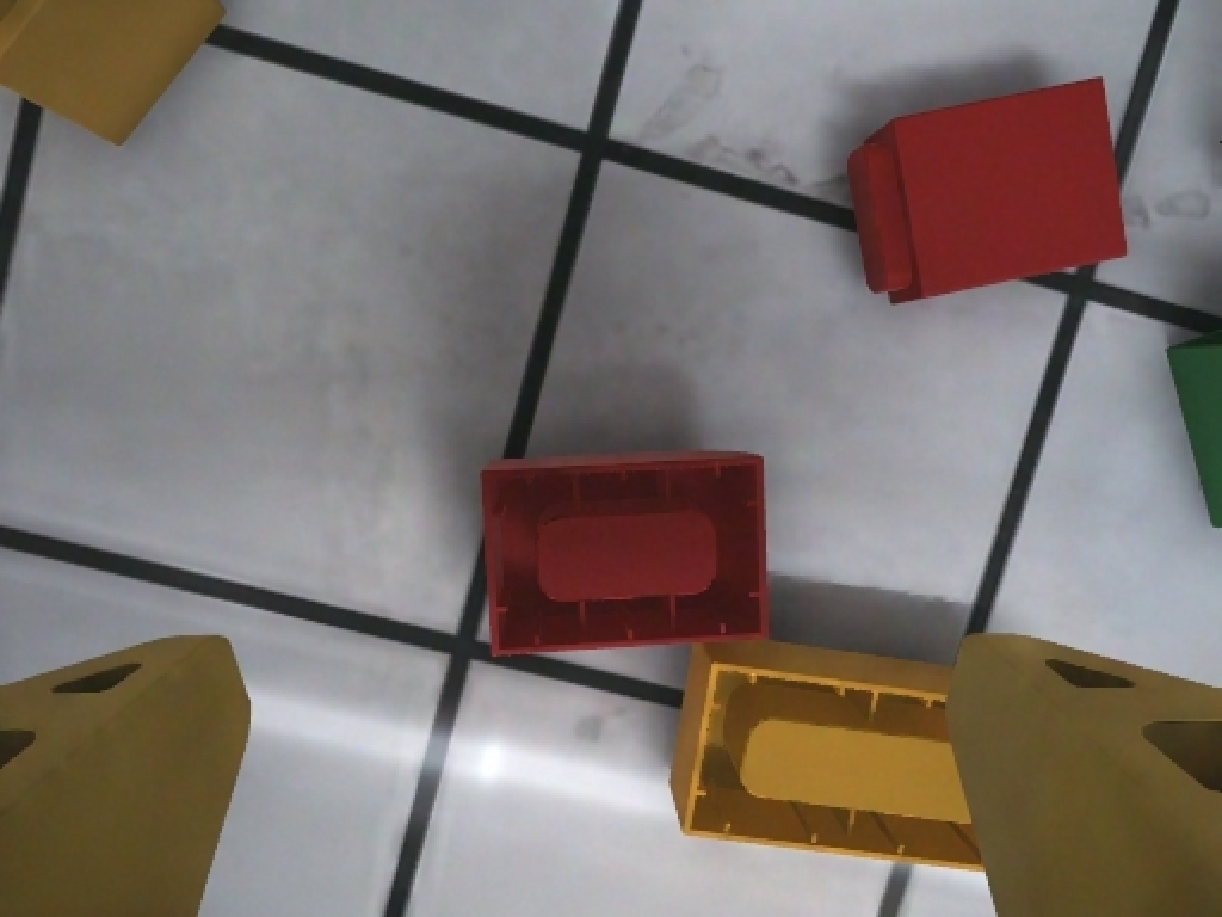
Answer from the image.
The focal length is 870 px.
Could you tell me the width of the red toy brick @ (669, 526)?
(A) 5.0 cm
(B) 3.3 cm
(C) 7.4 cm
(B)
What's the overall length of the red toy brick @ (669, 526)?
(A) 12.8 cm
(B) 7.8 cm
(C) 2.9 cm
(D) 4.8 cm
(D)
Can you tell how far the red toy brick @ (669, 526) is from the camera?
(A) 71.3 cm
(B) 25.0 cm
(C) 42.3 cm
(D) 14.8 cm
(D)
